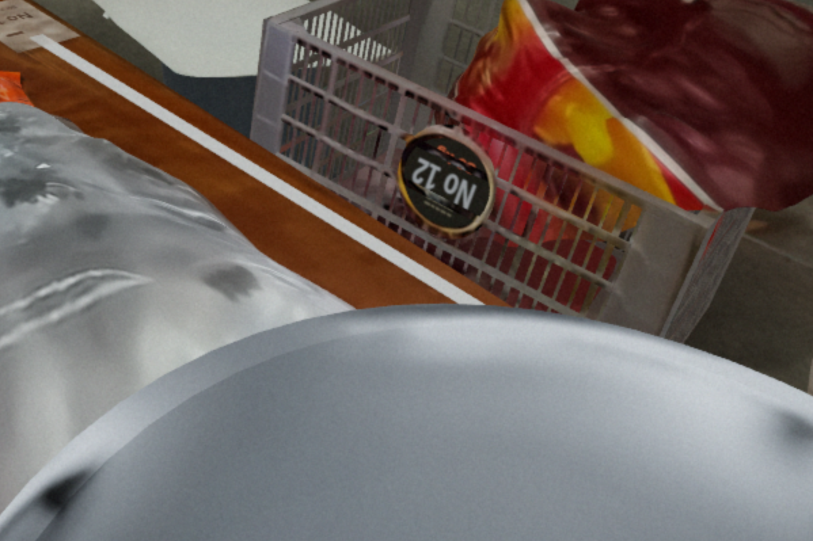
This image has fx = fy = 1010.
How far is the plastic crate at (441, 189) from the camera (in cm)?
94.6
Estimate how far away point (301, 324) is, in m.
0.291
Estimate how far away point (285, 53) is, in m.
0.925
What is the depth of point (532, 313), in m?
0.320
